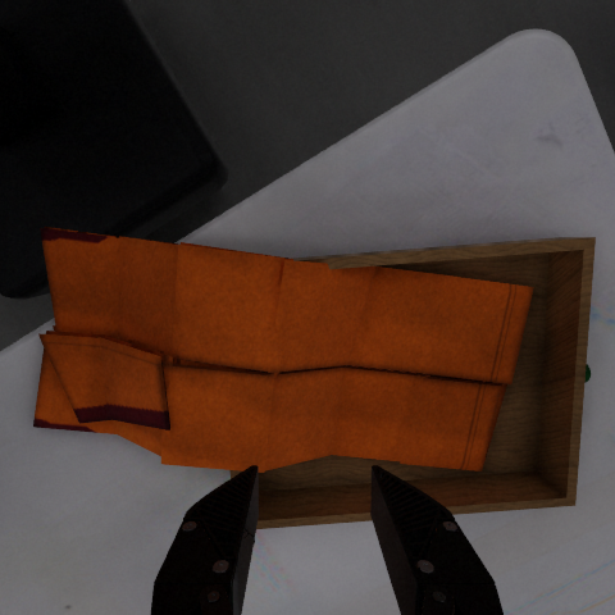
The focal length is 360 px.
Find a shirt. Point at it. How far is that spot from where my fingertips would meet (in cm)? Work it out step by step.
Where the fingertips would meet: pixel (314, 484), depth ≈ 18.4 cm
Shirt: pixel (305, 329), depth ≈ 25.9 cm
Forward = object depth − fingertip depth = 25.9 − 18.4 = 7.5 cm
Right of the fingertips ≈ -0.3 cm
Down from the fingertips ≈ -7.5 cm
Straight-line distance = √(forward² + right² + down²) = √(7.5² + (-0.3)² + (-7.5)²) = 10.6 cm
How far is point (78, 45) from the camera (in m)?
0.68
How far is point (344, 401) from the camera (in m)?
0.30
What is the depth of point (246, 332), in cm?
25.1
